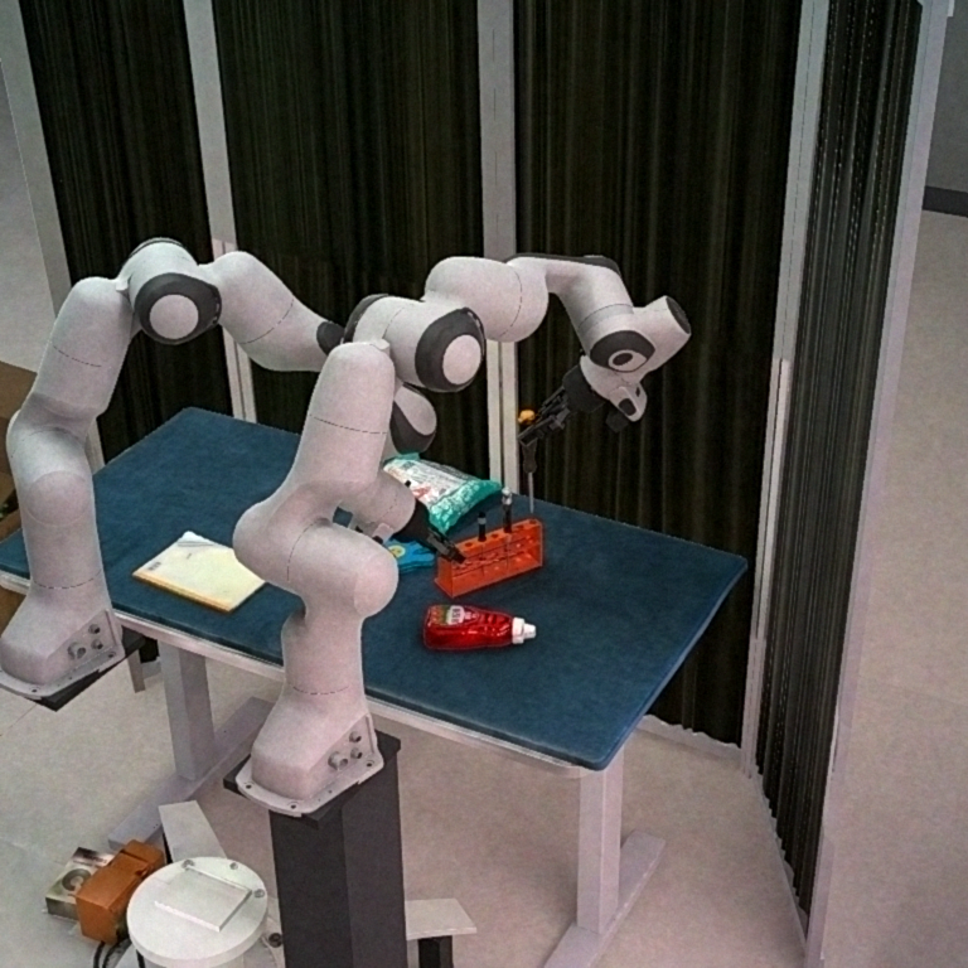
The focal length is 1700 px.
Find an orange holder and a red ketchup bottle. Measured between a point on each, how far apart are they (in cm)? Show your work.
Orange holder: at (532, 533), depth ≈ 290.4 cm
Red ketchup bottle: at (450, 627), depth ≈ 269.6 cm
Gap across the image ≈ 19.6 cm
Depth gap = 290.4 - 269.6 = 20.8 cm
Total distance = sqrt(gap across the image^2 + depth gap^2) = sqrt(19.6^2 + 20.8^2) = 28.6 cm
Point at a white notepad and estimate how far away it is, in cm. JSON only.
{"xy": [209, 580], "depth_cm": 288.5}
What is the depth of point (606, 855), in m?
3.031
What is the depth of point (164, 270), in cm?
241.4
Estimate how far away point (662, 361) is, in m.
2.651
